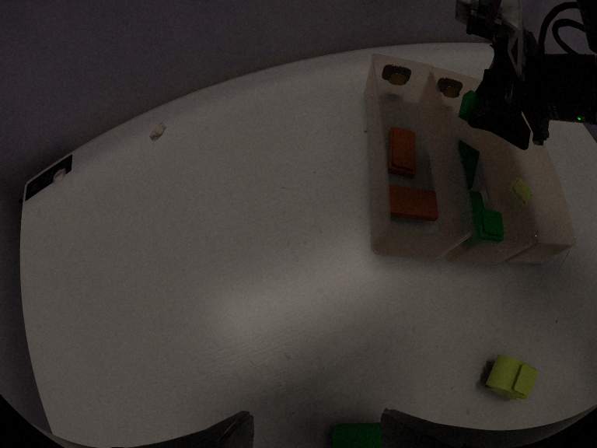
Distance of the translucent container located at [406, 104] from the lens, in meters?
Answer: 0.341 m from the camera.
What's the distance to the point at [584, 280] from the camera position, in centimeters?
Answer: I'd estimate 24.0 cm.
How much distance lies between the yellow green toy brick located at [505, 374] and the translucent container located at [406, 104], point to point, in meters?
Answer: They're about 0.348 m apart.
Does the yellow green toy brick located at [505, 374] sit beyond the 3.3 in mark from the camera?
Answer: yes
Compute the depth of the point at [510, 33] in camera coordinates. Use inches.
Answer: I'd say 4.6 in.
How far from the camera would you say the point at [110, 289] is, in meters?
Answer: About 0.244 m from the camera.
